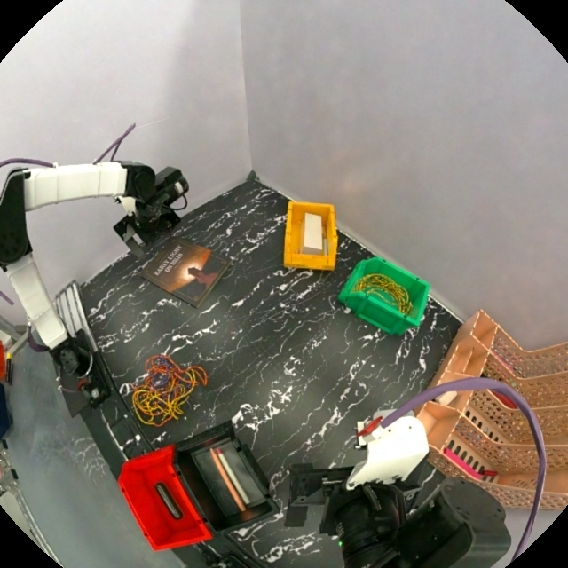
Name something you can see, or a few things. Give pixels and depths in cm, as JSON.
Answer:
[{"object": "white box", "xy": [314, 223], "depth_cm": 62.5}, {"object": "green bin", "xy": [393, 319], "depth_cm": 48.1}, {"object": "red bin", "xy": [148, 470], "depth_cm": 33.5}, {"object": "light orange writing utensil", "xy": [238, 499], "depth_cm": 31.6}, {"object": "black bin", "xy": [220, 509], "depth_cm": 30.6}, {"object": "yellow bin", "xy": [298, 258], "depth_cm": 57.0}]

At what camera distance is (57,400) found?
38.3 cm

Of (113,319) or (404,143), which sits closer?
(404,143)

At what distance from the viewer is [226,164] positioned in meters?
0.76

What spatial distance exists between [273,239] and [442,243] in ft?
1.42

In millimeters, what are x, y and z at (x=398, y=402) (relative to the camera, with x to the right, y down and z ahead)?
(232, 241, 428)

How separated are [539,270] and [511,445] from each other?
347mm

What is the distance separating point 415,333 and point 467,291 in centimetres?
17.2

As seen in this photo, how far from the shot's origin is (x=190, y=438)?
36.2cm

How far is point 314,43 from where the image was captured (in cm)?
35.9

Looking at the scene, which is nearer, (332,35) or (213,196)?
(332,35)

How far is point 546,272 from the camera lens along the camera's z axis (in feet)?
0.99

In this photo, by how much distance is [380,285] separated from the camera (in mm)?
583

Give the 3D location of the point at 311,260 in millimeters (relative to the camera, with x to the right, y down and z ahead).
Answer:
(63, -54, 570)

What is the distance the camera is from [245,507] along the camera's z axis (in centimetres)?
31.3

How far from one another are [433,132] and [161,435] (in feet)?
2.58

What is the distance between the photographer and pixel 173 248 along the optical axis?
63.3 cm

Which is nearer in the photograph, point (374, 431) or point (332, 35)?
point (374, 431)
